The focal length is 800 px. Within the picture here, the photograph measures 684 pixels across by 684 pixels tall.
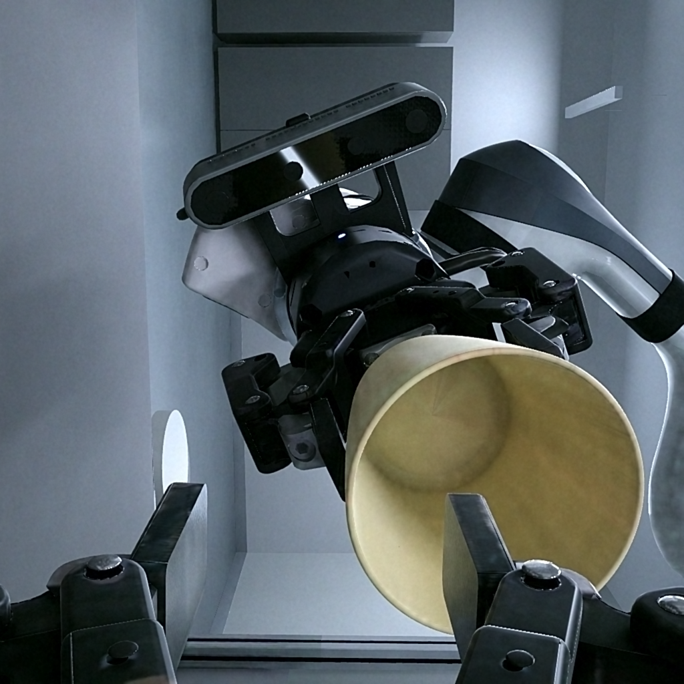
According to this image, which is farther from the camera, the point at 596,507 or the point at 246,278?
the point at 246,278

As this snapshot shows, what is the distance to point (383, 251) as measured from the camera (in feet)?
1.13

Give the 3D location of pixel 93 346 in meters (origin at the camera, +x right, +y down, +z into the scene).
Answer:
(-0.287, 0.005, 0.917)

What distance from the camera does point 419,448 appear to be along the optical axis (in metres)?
0.28

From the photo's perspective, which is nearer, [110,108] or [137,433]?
[110,108]

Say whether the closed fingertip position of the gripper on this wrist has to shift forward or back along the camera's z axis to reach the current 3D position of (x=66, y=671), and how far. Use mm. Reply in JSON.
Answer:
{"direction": "back", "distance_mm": 79}

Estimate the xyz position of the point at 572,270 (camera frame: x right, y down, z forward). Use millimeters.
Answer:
(142, -44, 490)

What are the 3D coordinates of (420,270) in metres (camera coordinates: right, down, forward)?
(0.036, -0.033, 0.368)

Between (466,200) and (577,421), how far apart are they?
0.916ft

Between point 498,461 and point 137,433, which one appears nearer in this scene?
point 498,461

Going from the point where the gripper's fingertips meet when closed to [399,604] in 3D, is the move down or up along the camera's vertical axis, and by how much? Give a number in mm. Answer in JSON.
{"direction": "down", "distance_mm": 25}

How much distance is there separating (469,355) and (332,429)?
6.9cm

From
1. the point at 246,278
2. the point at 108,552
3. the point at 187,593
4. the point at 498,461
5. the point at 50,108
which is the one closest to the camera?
the point at 187,593

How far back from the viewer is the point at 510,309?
27.5 centimetres

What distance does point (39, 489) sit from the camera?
75.8cm

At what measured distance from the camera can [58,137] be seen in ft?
2.65

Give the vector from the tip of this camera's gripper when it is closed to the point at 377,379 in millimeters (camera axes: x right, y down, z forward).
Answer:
(12, -30, 58)

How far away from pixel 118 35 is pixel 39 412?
0.53 meters

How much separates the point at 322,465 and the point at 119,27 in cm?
91.7

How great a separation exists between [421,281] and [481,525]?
214 millimetres

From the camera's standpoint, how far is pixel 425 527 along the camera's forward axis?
253 mm

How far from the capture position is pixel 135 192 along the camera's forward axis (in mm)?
1098

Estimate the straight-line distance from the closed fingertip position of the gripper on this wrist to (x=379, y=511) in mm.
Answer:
82

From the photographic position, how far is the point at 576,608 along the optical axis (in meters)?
0.11

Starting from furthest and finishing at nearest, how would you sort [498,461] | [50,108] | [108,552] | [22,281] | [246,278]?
[108,552] > [50,108] > [22,281] > [246,278] > [498,461]

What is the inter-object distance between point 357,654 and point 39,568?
0.64m

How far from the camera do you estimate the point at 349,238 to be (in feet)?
1.18
